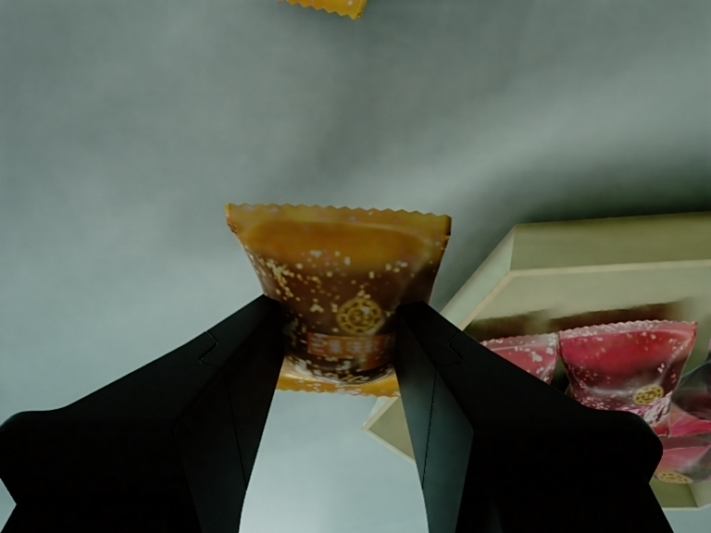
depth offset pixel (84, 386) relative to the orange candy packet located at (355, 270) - 17 cm.
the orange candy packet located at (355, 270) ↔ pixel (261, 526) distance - 40 cm.
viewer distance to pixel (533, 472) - 8 cm.
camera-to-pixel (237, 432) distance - 11 cm.
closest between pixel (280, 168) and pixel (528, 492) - Pixel (528, 492).
